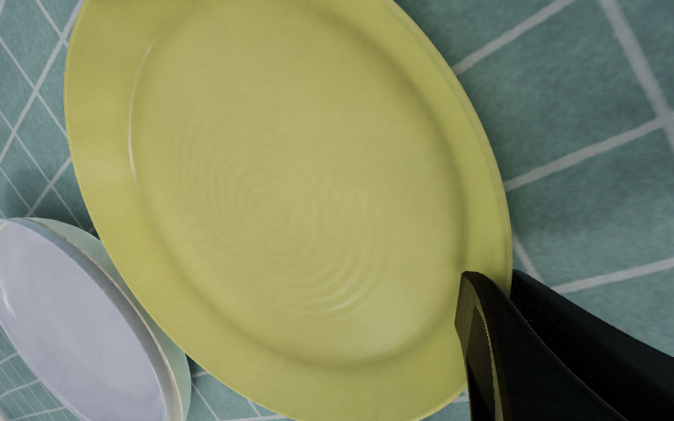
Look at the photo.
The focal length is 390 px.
For pixel (230, 91) and pixel (364, 372), which is farther from the camera?
Pixel (364, 372)
Tell me the distance between the camera and pixel (190, 189). In cm, please. A rough figure will do.
Approximately 18cm
the depth at pixel (488, 368) in cm? A rough figure will do.
Approximately 9cm
Okay, pixel (354, 401) versus pixel (586, 231): which one's closer to the camera?
Pixel (586, 231)
Tell me the distance between the camera and pixel (408, 207). In cm, please. A rough figure will do.
Approximately 13cm
How far apart, point to point, are pixel (586, 231) and pixel (364, 372) in cm? A rough figure will do.
Approximately 10cm
